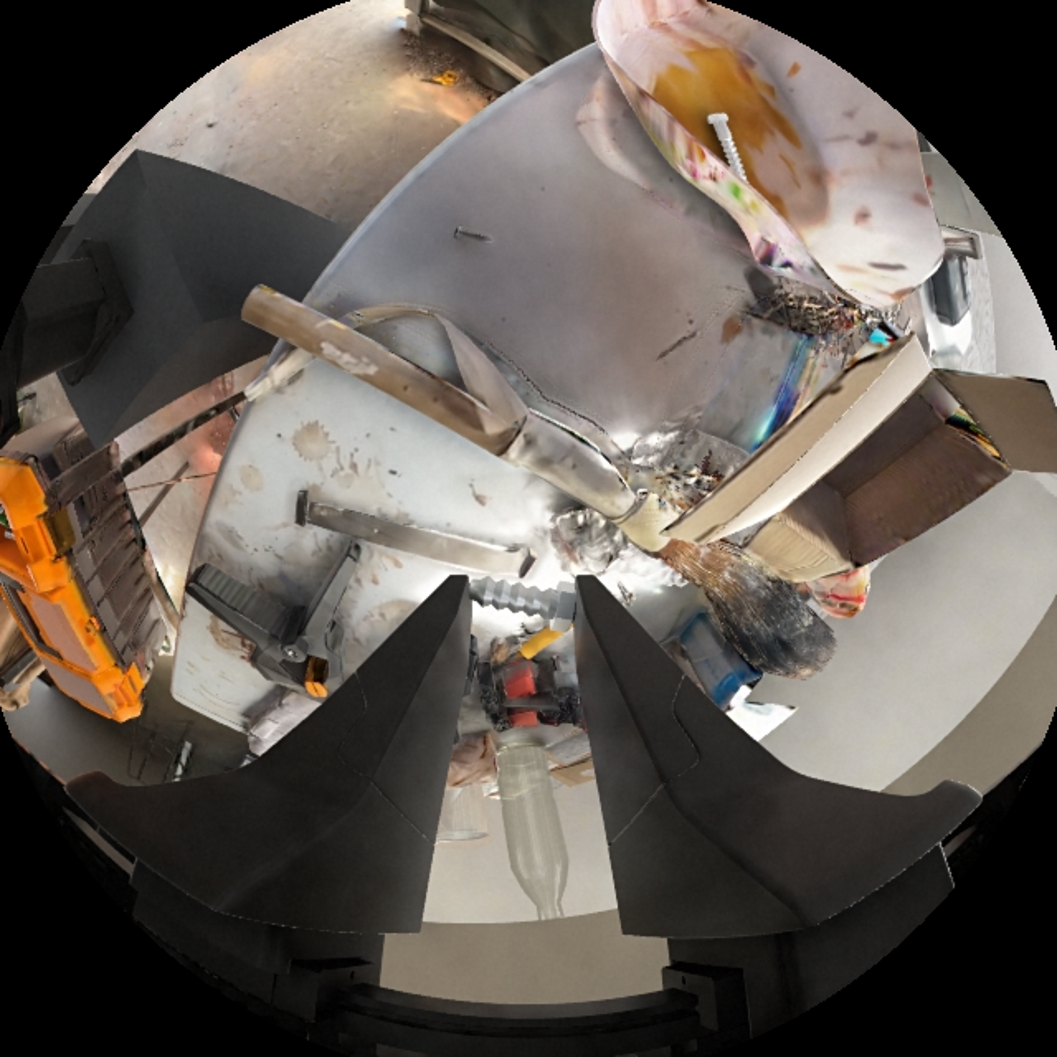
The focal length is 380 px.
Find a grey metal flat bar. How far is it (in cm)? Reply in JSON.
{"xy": [476, 560], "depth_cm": 23.5}
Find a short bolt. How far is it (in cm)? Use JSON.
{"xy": [559, 613], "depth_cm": 7.7}
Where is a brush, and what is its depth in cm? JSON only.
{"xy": [590, 478], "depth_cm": 18.3}
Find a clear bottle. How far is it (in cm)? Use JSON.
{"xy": [529, 854], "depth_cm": 30.1}
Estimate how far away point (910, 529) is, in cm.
14.4
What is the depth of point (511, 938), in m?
0.527
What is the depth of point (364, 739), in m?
0.039
